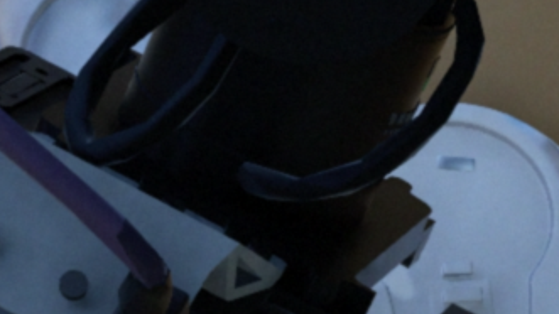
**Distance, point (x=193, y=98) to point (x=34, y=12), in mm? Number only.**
203

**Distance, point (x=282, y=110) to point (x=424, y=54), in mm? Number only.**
33

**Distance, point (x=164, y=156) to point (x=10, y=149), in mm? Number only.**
112

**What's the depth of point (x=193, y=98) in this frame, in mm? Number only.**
800

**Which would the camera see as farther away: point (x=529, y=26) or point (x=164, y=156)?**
point (x=529, y=26)

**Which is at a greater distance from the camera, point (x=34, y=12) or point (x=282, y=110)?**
point (x=34, y=12)

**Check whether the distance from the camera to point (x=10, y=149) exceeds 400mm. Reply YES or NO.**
YES

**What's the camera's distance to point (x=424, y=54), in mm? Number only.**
848

